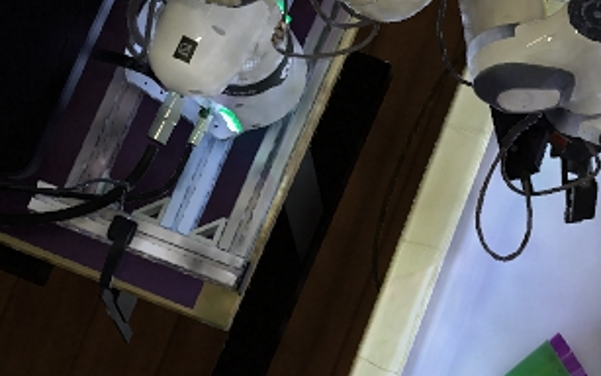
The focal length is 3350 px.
> Looking at this photo, what's the depth of the purple cup @ 576,375 in m? A rough figure will do. Format: JSON
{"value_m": 4.2}
> Looking at this photo, what's the depth of the point at 365,132 in m? A rough figure will do. Format: JSON
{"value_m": 5.0}
> Looking at this photo, what's the depth of the point at 110,235 in m? A rough figure will do. Format: JSON
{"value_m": 4.1}
